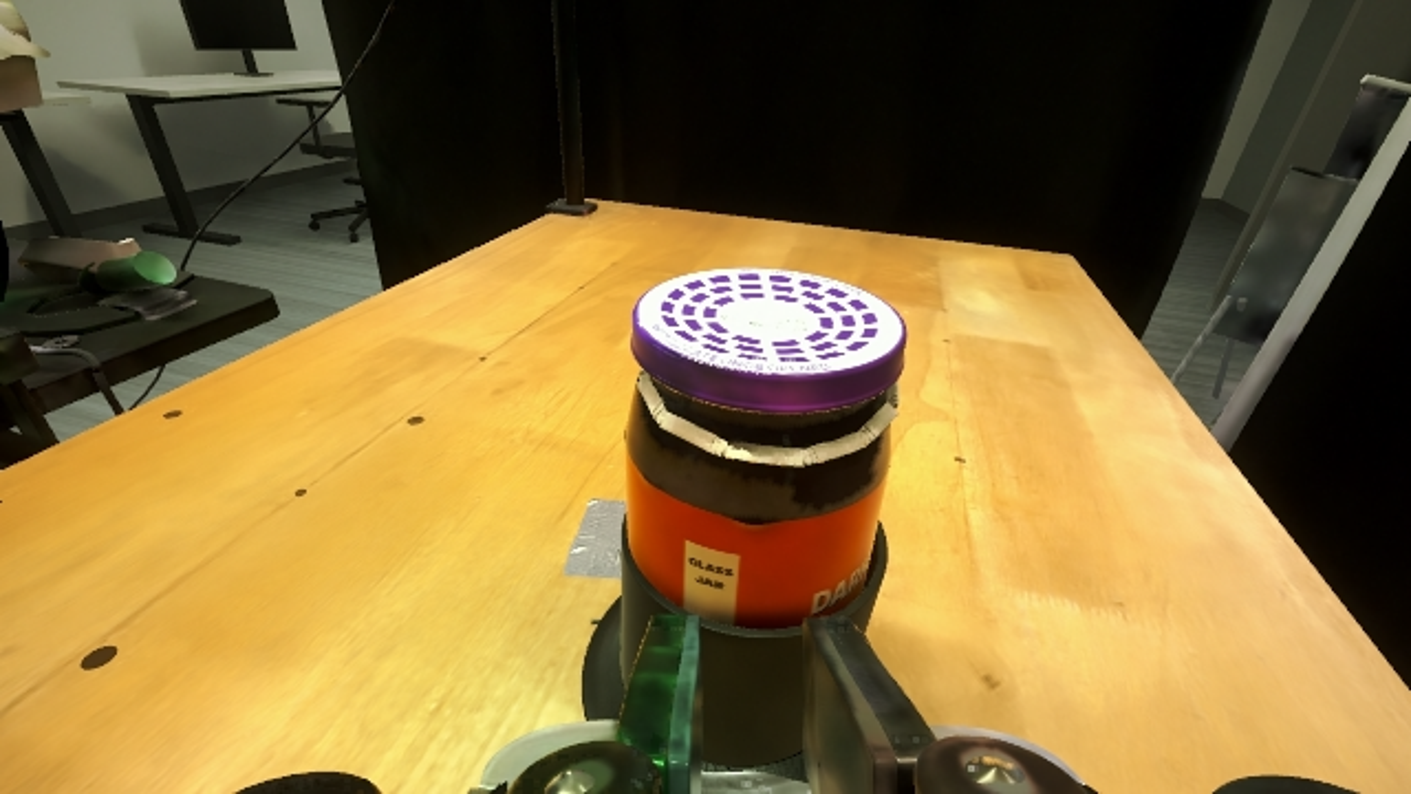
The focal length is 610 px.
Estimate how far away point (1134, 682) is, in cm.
22.0
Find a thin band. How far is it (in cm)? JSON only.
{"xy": [825, 453], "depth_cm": 13.2}
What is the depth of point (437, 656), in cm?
21.7
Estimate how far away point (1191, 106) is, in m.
0.648
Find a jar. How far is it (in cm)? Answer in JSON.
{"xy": [796, 523], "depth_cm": 13.7}
